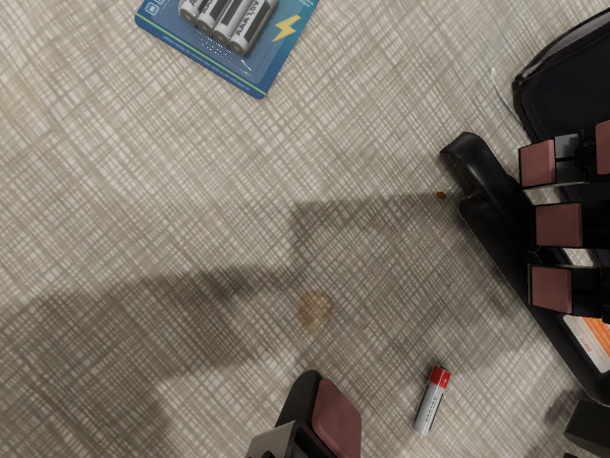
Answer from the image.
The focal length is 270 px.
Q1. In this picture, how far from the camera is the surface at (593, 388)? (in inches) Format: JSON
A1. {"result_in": 8.5}

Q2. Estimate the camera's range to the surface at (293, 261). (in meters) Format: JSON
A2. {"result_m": 0.173}

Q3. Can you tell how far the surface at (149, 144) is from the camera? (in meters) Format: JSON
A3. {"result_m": 0.151}

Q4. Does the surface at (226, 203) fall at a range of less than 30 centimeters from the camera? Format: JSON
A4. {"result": true}

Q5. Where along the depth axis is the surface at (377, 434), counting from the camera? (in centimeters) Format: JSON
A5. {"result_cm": 18.5}

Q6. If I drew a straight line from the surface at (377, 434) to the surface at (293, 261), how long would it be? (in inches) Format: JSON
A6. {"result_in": 5.0}

